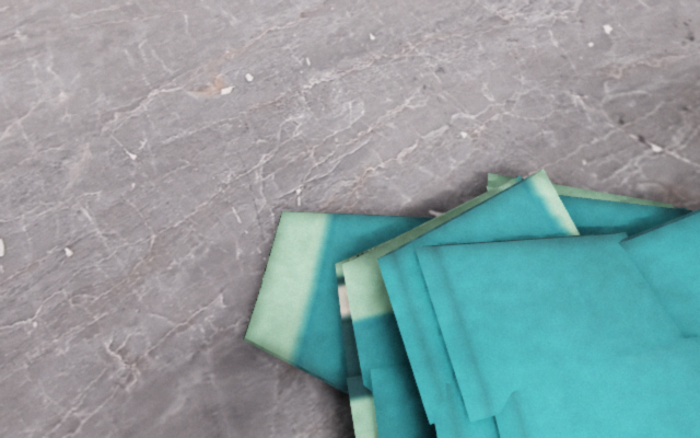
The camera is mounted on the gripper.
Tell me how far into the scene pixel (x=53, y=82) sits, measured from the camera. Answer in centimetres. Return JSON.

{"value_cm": 21.3}

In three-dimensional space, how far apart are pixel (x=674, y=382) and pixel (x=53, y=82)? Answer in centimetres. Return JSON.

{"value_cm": 30.3}

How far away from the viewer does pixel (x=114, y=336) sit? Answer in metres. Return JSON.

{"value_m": 0.163}

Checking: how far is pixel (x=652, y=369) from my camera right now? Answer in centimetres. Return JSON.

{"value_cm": 12.0}

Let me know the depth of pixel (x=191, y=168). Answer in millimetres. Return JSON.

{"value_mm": 192}

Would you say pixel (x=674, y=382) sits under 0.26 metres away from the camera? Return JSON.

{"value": true}

